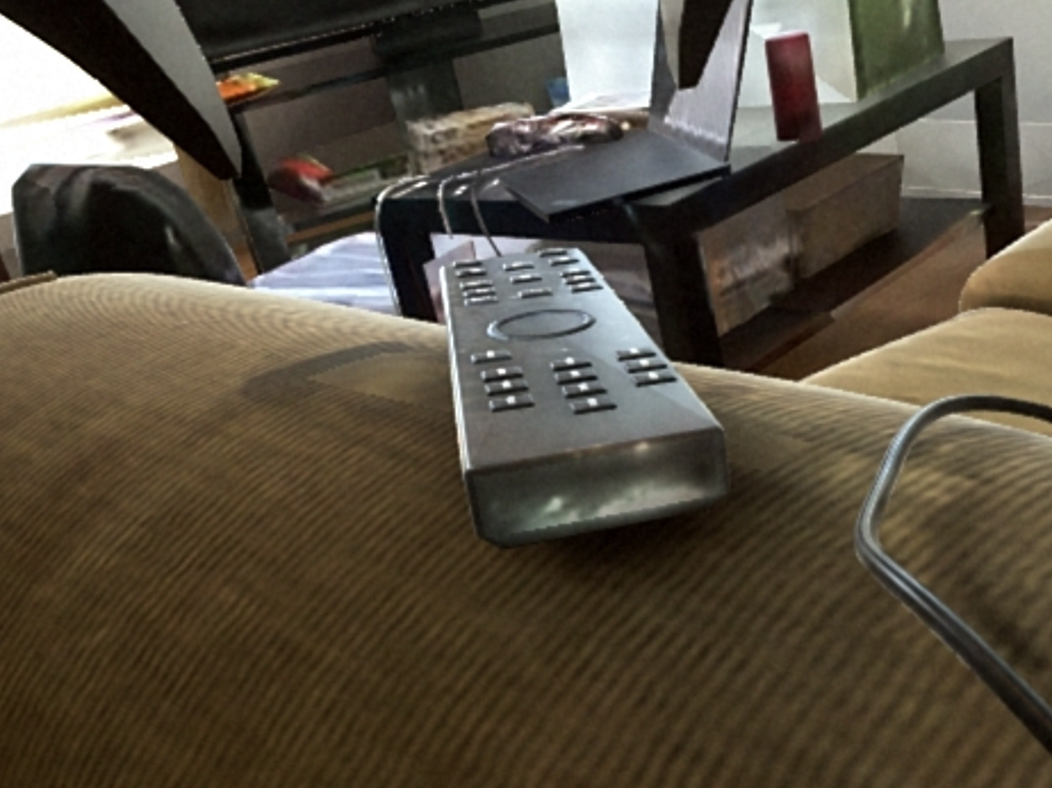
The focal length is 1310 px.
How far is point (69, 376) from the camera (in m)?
0.372
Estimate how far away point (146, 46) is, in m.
0.217
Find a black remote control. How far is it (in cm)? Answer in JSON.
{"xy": [533, 363], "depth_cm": 26.5}
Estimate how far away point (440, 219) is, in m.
1.797
